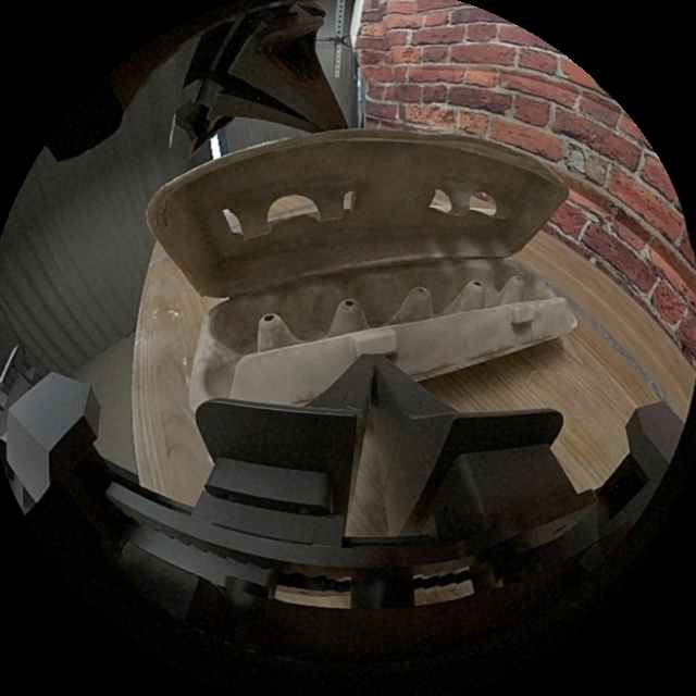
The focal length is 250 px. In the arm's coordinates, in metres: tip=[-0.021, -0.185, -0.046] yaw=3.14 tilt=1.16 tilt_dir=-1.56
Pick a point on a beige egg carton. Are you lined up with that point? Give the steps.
Beige egg carton: pixel (431, 275)
Going straight down, the gripper lands at: (369, 368)
Gap right in the image ≈ 0.055 m
Gap up in the image ≈ 0.112 m
Image right, in the arm's axes = (cos(yaw), sin(yaw)) = (cos(3.14), sin(3.14)) = (-1.000, 0.002)
Image up, in the arm's axes = (-sin(yaw), cos(yaw)) = (-0.002, -1.000)
Move = gap right × image right + gap up × image up = 0.055 × (-1.000, 0.002) + 0.112 × (-0.002, -1.000) = (-0.055, -0.112) m
Goal = tip + move = (-0.021, -0.185) + (-0.055, -0.112) = (-0.076, -0.297) m
Distance to move = √((-0.055)² + (-0.112)²) = 0.125 m
Lined up (within 0.02 m)? 0.125 ≥ 0.02, so no
